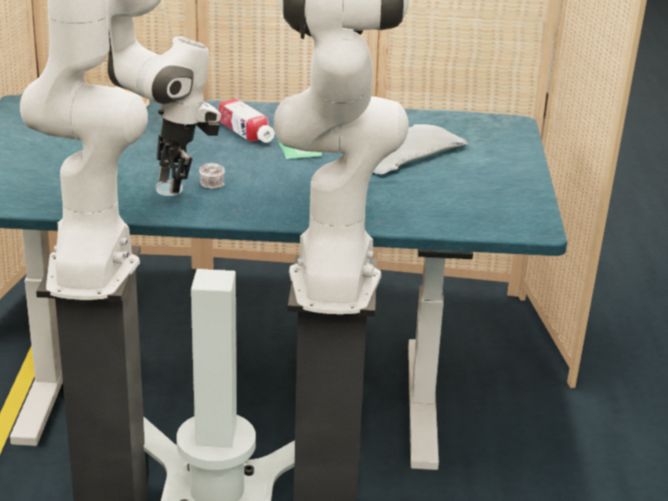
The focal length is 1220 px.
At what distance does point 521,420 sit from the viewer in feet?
10.92

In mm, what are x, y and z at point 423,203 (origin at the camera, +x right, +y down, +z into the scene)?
(205, -109, 2812)

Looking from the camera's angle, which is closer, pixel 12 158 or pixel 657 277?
pixel 12 158

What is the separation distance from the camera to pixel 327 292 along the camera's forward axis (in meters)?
2.38

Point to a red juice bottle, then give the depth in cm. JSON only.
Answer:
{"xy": [250, 123], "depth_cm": 304.8}

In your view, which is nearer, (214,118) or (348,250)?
(348,250)

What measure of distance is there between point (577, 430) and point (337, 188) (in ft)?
4.26

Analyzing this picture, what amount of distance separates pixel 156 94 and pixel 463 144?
864 millimetres

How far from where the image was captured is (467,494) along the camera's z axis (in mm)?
3056

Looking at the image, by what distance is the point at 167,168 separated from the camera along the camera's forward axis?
2.78 metres

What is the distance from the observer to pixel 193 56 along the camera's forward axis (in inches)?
102.58

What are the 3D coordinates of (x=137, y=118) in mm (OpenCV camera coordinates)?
(-372, -250, 2305)

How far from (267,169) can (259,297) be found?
3.153ft

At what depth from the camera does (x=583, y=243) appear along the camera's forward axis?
333.6 cm

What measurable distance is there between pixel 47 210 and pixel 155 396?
825mm

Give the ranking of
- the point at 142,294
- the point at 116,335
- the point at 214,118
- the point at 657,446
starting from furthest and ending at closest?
the point at 142,294, the point at 657,446, the point at 214,118, the point at 116,335

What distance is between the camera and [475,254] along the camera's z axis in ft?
12.61

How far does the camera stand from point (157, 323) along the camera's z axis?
12.091ft
